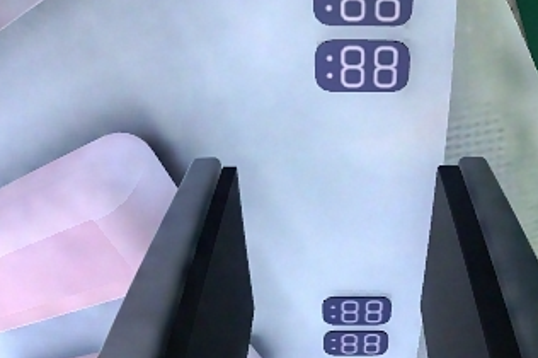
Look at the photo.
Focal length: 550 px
[INFO] camera-to-display sticker located at [363, 75] distance: 10.4 centimeters.
[INFO] the display sticker located at [363, 75] length: 1.8 centimeters.
